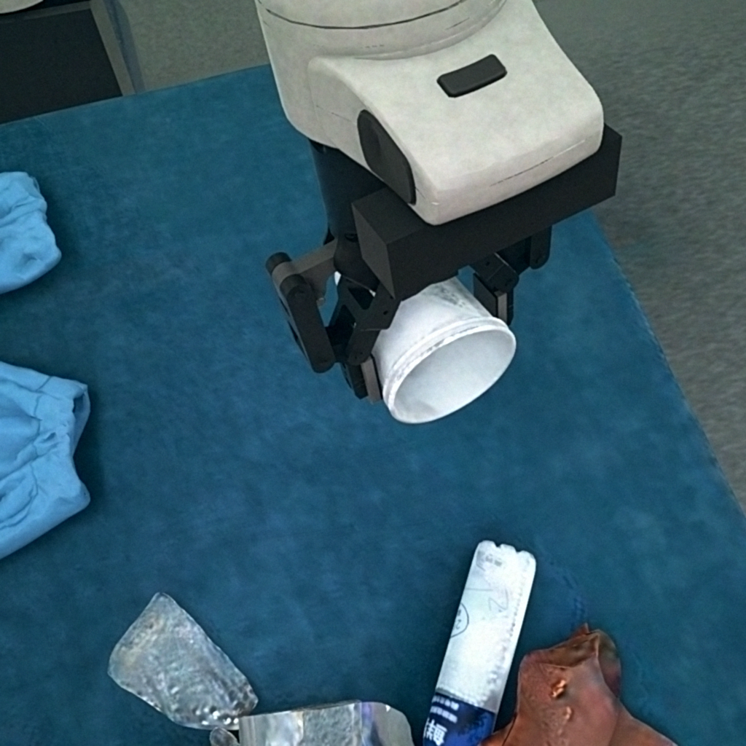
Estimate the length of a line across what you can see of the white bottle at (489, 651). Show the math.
Physical span: about 4.3 cm
Opposite edges: (449, 641), (512, 658)
Apparent span = sqrt((512 - 449)^2 + (658 - 641)^2) = 65 px
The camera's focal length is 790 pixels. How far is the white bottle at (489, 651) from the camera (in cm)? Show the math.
Depth = focal length * physical span / apparent span = 790 * 4.3 / 65 = 52.3 cm
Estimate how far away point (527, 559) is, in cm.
54.1
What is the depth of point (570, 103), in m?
0.241
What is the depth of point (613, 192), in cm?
28.3
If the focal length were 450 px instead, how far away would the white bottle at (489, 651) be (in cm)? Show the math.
Depth = focal length * physical span / apparent span = 450 * 4.3 / 65 = 29.8 cm
